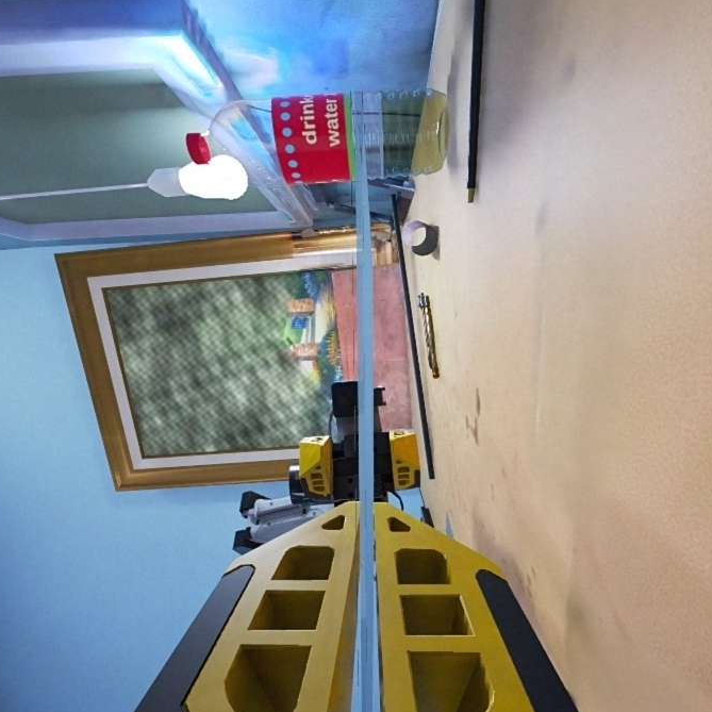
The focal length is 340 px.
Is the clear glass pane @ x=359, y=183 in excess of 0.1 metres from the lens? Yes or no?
No
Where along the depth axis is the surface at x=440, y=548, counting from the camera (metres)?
0.069 metres
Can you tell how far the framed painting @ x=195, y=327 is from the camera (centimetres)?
124.3 centimetres
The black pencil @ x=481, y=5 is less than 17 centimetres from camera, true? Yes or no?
No
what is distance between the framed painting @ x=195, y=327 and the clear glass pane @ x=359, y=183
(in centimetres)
130.5 centimetres
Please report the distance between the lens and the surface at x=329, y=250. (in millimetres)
1158 millimetres
